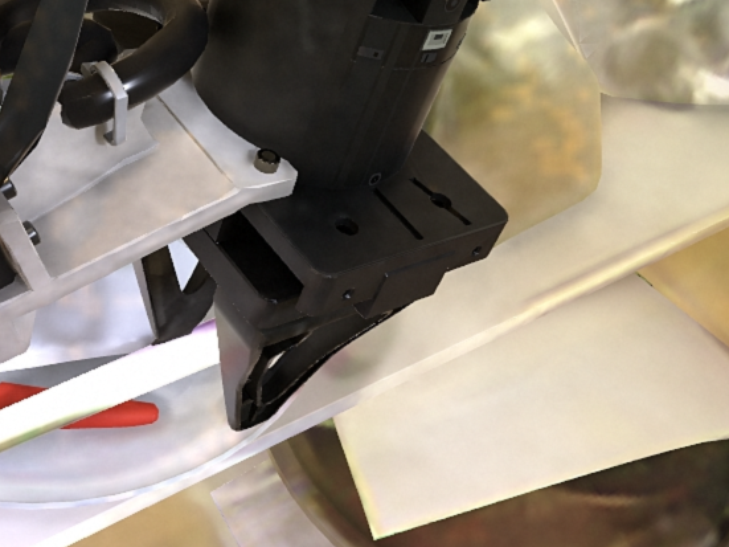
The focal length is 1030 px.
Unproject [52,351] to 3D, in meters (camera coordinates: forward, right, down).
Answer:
(0.379, -0.113, 0.028)

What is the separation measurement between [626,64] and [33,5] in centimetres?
43.3

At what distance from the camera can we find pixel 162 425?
37.9 centimetres

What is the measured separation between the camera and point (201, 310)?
325mm

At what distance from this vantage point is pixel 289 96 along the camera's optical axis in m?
0.222

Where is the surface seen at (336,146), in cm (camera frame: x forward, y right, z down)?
(23.0, -0.6, -2.8)

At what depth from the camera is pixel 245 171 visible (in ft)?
0.733

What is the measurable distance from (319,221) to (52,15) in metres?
0.074

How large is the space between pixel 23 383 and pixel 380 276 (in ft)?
0.680

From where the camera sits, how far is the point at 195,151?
0.225 meters

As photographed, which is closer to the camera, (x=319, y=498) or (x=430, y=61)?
(x=430, y=61)

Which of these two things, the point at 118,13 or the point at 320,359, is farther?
the point at 320,359

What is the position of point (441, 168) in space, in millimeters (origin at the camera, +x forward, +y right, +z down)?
(261, 19, -26)

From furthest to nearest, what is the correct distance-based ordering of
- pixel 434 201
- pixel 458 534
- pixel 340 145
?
pixel 458 534 > pixel 434 201 > pixel 340 145

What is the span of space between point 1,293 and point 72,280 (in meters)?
0.014

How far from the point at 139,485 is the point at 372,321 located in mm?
105

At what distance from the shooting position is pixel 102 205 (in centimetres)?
21.9

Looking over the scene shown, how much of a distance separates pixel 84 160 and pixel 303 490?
53.7cm

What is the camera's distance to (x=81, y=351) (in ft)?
1.273

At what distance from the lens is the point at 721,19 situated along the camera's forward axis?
58.2 centimetres

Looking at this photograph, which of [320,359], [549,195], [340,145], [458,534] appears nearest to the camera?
[340,145]

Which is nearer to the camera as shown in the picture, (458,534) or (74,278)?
(74,278)

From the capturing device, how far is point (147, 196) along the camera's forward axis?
0.220 m
